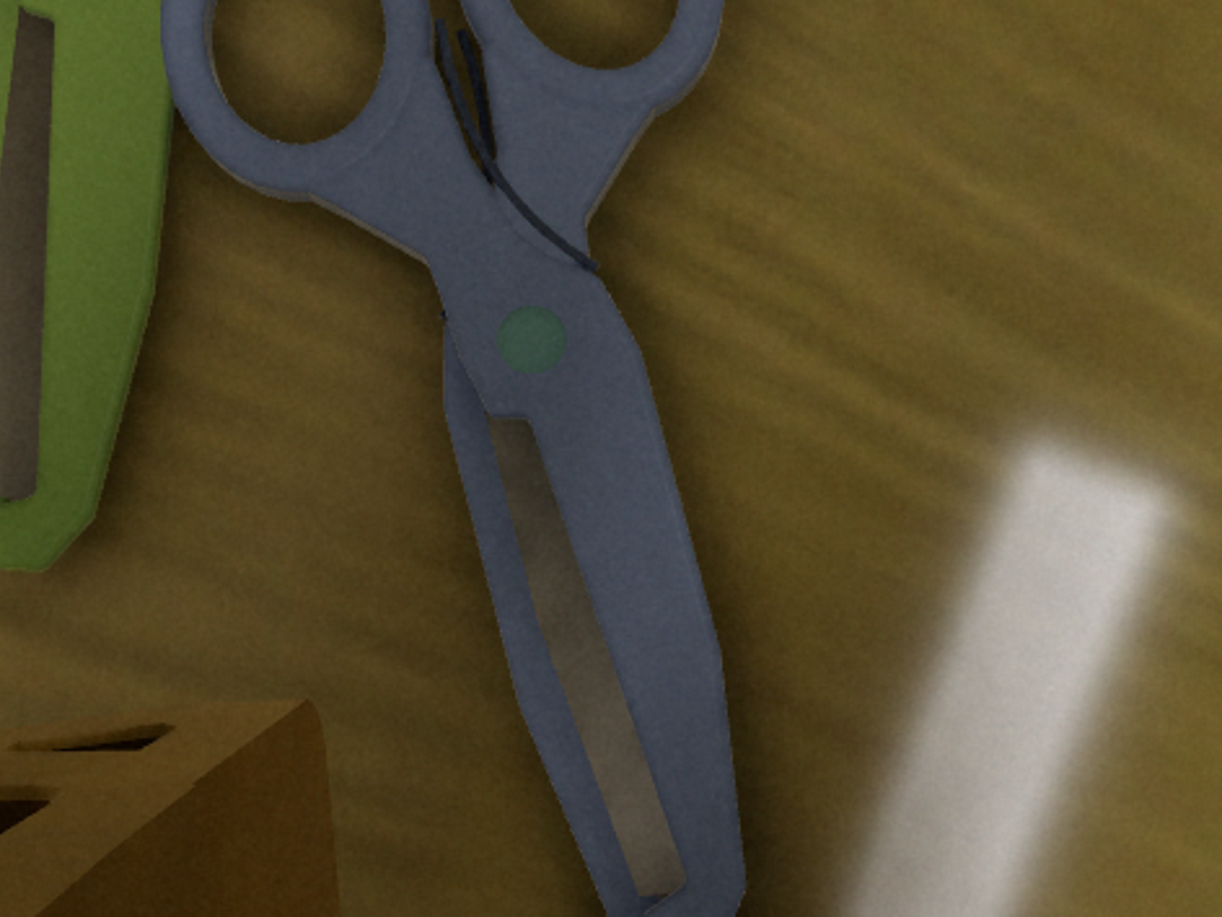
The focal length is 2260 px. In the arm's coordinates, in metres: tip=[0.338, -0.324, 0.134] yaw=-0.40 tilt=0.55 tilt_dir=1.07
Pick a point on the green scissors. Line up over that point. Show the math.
Green scissors: at (71, 154)
Going straight down, the gripper lands at: (743, 754)
Error right in the picture ≈ -0.074 m
Error up in the picture ≈ 0.065 m
Picture right, in the arm's axes = (cos(yaw), sin(yaw)) = (cos(-0.40), sin(-0.40)) = (0.921, -0.389)
Picture up, in the arm's axes = (-sin(yaw), cos(yaw)) = (0.389, 0.921)
Move = error right × picture right + error up × picture up = -0.074 × (0.921, -0.389) + 0.065 × (0.389, 0.921) = (-0.043, 0.089) m
New position = tip + move = (0.338, -0.324) + (-0.043, 0.089) = (0.295, -0.235) m
Length of the move = √((-0.043)² + 0.089²) = 0.099 m
Lined up before moving (within 0.02 m)? 0.099 ≥ 0.02, so no
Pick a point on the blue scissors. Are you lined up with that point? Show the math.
Blue scissors: at (508, 356)
Going straight down, the gripper lands at: (743, 754)
Error right in the picture ≈ -0.026 m
Error up in the picture ≈ 0.043 m
Picture right, in the arm's axes = (cos(yaw), sin(yaw)) = (cos(-0.40), sin(-0.40)) = (0.921, -0.389)
Picture up, in the arm's axes = (-sin(yaw), cos(yaw)) = (0.389, 0.921)
Move = error right × picture right + error up × picture up = -0.026 × (0.921, -0.389) + 0.043 × (0.389, 0.921) = (-0.007, 0.050) m
New position = tip + move = (0.338, -0.324) + (-0.007, 0.050) = (0.331, -0.274) m
Length of the move = √((-0.007)² + 0.050²) = 0.050 m
Lined up (within 0.02 m)? 0.050 ≥ 0.02, so no
